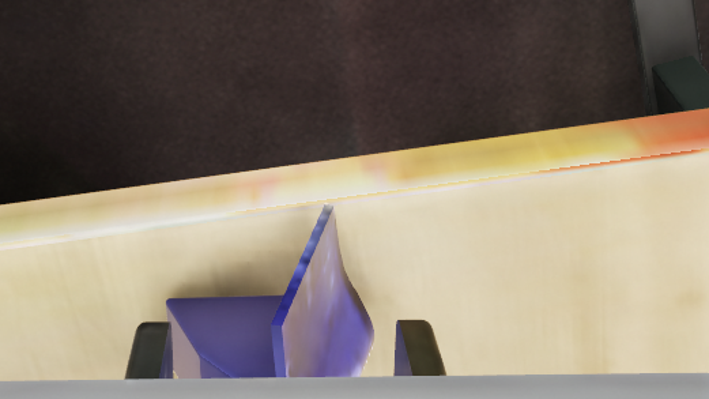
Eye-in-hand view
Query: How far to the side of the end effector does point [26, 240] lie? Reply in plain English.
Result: My estimate is 6.1 centimeters to the left.
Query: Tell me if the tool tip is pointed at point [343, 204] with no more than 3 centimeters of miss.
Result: Yes.
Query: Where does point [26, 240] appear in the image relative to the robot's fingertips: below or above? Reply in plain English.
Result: Point [26, 240] appears above the robot's fingertips in the image.
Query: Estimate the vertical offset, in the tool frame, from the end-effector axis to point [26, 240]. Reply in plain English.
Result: Go 0.3 centimeters up.
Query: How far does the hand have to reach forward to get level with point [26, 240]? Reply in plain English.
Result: 5.0 centimeters in the pointing direction.
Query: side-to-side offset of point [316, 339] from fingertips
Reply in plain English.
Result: Around 0.7 centimeters to the right.
